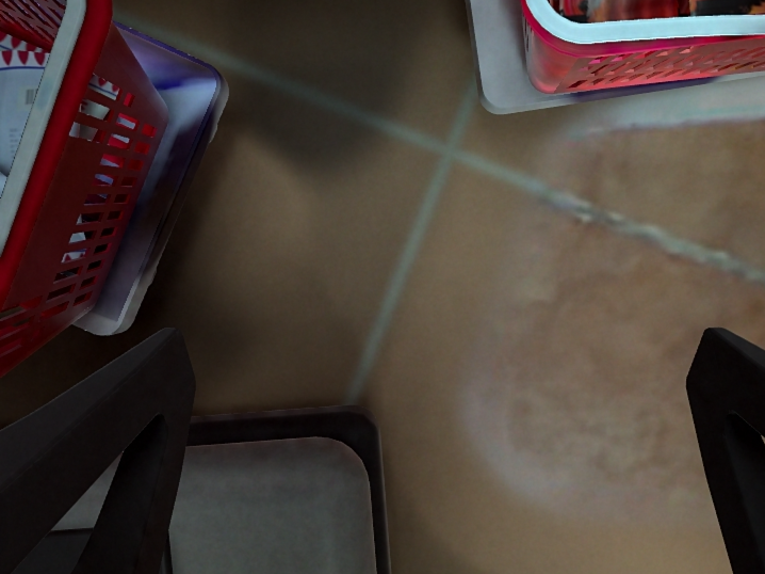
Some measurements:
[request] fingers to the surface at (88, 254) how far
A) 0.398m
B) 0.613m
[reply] A)
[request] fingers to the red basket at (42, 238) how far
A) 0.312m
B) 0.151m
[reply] A)
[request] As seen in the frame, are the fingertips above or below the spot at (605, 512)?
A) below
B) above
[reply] B)
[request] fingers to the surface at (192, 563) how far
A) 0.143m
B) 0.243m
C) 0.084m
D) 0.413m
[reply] D)
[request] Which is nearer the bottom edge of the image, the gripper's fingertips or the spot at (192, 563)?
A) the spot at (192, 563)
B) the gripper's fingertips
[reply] A)
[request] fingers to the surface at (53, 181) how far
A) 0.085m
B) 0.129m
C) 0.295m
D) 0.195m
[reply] C)
